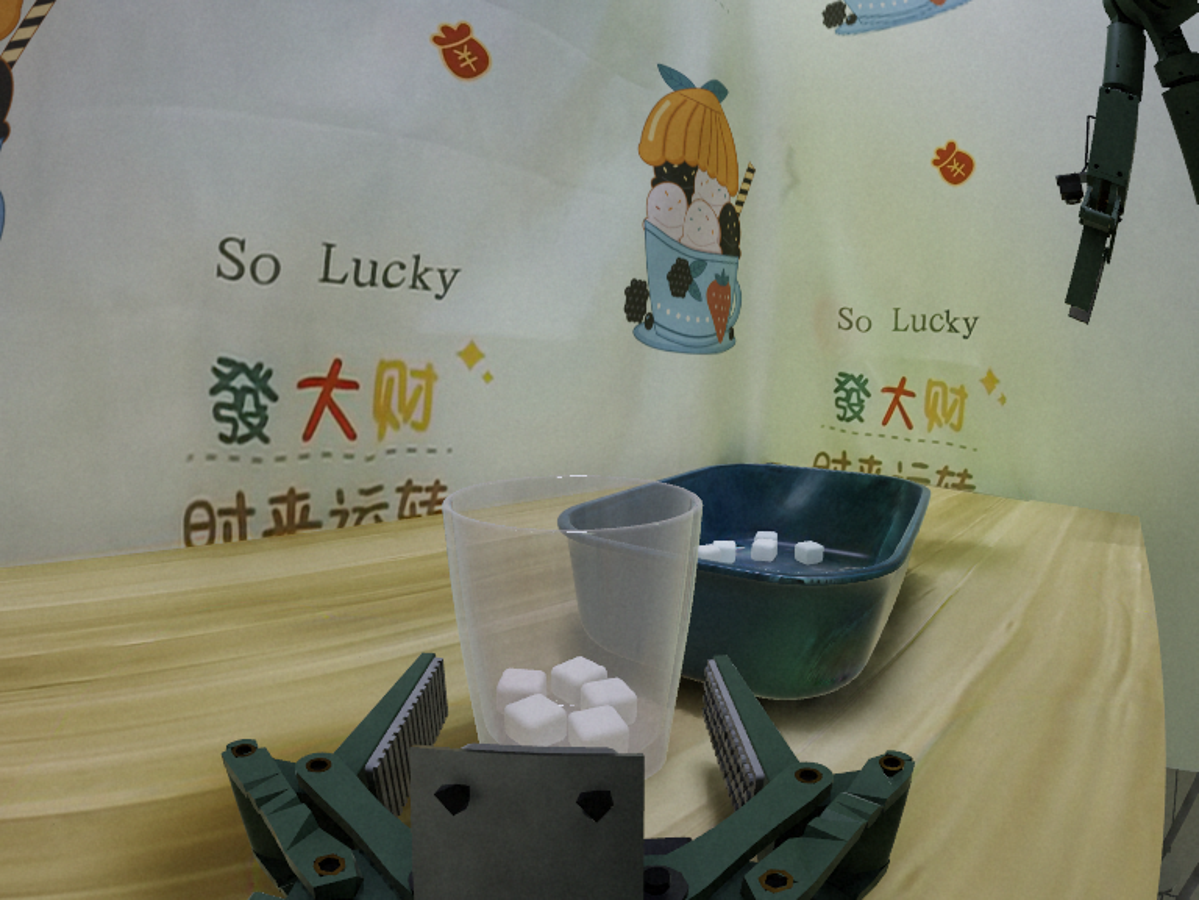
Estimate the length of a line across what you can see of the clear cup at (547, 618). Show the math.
Physical span ≈ 6.9 cm
Edges: (454, 608), (686, 633)
Span in pixels = √((686 − 454)² + (633 − 608)²) = 233 px
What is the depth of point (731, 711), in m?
0.148
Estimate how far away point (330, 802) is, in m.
0.095
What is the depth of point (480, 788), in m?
0.060
